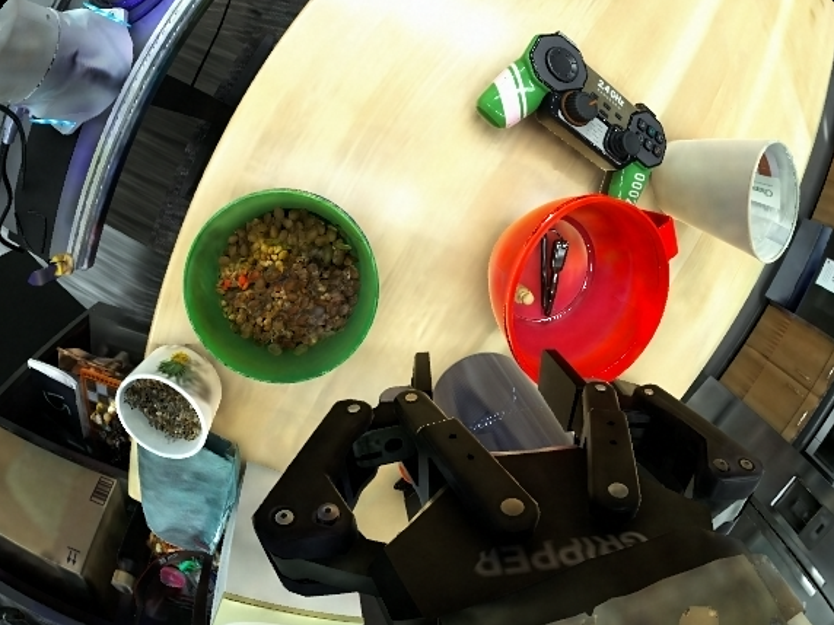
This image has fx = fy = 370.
Report the horizontal and vertical correction that brings the gripper in line with the green bowl at (312, 366). (Unit: centimeters)

9.9 cm to the left / 2.9 cm down.

up/down in my cam frame to face the small white bowl at (165, 363)

Down.

remaining gripper advance to the white cup at (694, 179)? (Unit: centimeters)

Around 9.4 cm.

Is the red bowl at (624, 245) leftward or rightward of the gripper?

Right.

